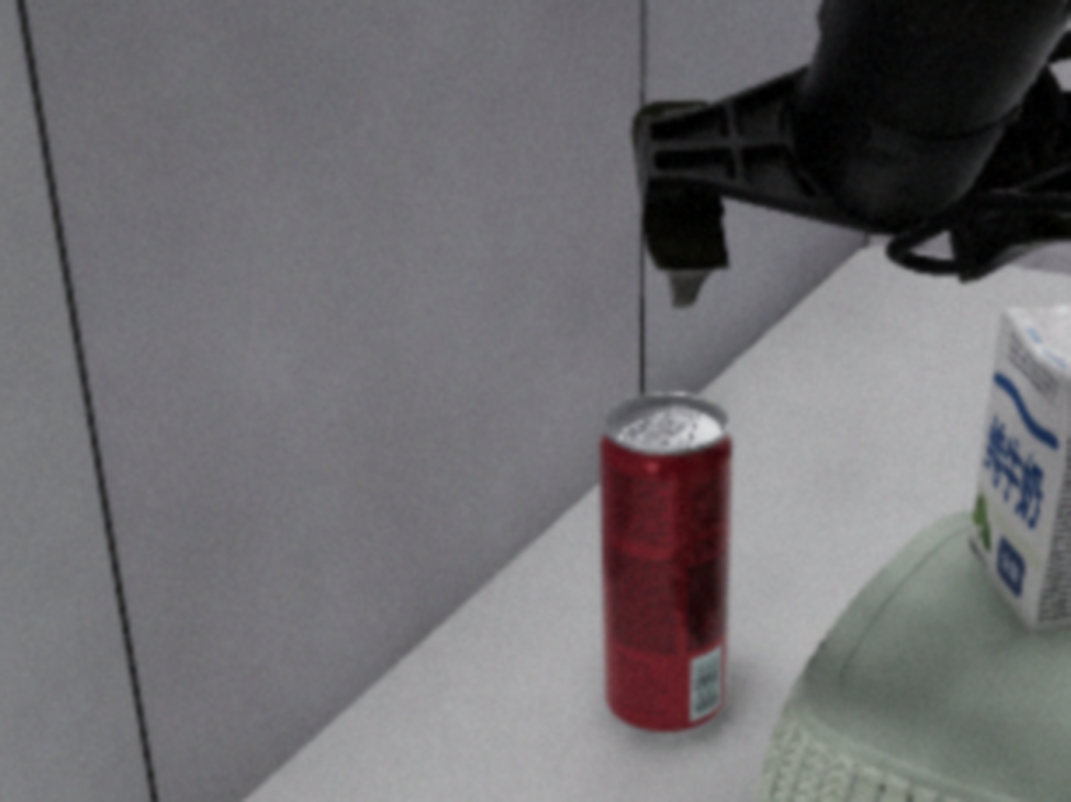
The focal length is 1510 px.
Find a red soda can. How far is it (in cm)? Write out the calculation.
Location: (652, 684)
Endpoints: (665, 393), (665, 738)
Size in the image = 738 - 393 = 345 px
Actual size: about 15.2 cm
Distance from the camera = focal length * actual size / size in the image = 1510 * 15.2 / 345 = 66.5 cm
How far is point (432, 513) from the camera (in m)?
0.726
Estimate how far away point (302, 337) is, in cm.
61.2
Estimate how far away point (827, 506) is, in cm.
85.9
